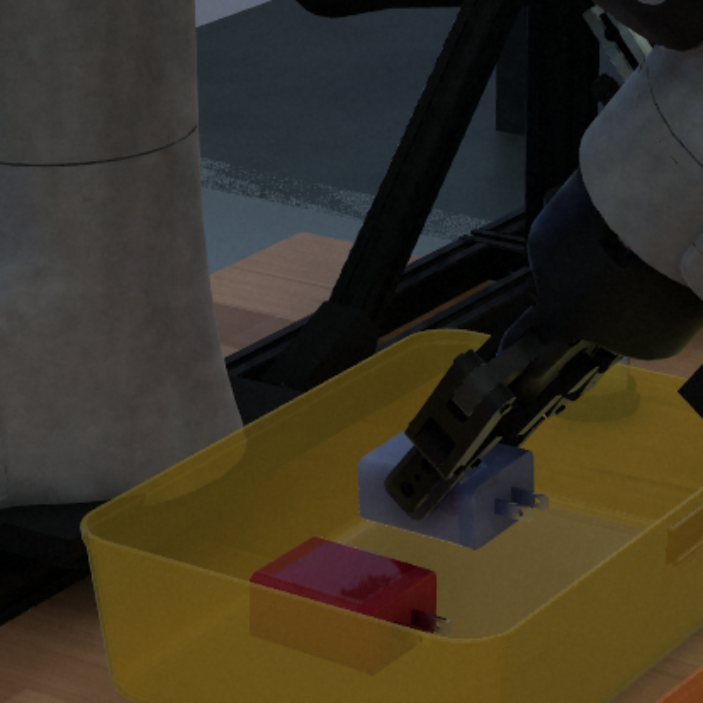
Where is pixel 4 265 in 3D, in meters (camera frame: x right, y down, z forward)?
(-0.134, -0.033, 1.099)

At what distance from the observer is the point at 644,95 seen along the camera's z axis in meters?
1.00

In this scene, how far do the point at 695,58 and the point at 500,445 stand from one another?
232 millimetres

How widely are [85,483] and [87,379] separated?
0.136 feet

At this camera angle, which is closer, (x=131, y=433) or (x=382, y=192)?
(x=131, y=433)

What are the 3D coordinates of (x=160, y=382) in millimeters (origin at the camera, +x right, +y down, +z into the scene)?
(-76, 12, 1126)

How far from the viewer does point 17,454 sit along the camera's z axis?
111.1cm

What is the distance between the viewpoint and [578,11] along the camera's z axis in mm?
1401

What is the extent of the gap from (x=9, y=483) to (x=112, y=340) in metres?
0.07

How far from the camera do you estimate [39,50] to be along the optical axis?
3.496ft

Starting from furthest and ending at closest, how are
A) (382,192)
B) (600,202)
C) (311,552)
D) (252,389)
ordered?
1. (382,192)
2. (252,389)
3. (311,552)
4. (600,202)

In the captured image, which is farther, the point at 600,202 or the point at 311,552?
the point at 311,552

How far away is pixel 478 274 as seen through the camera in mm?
1475

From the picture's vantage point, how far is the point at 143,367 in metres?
1.12

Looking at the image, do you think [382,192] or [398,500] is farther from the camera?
[382,192]

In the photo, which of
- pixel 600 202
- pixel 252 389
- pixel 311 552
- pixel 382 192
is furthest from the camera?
pixel 382 192

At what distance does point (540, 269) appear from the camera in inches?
41.42

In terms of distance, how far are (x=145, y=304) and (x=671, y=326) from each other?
211 millimetres

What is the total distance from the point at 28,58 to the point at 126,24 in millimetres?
39

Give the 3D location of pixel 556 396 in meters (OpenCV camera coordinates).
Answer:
(0.078, 0.017, 1.081)

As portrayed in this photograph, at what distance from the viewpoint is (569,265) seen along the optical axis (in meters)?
1.04

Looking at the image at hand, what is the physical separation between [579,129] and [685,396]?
427 millimetres

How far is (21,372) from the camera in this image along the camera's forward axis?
110.3cm
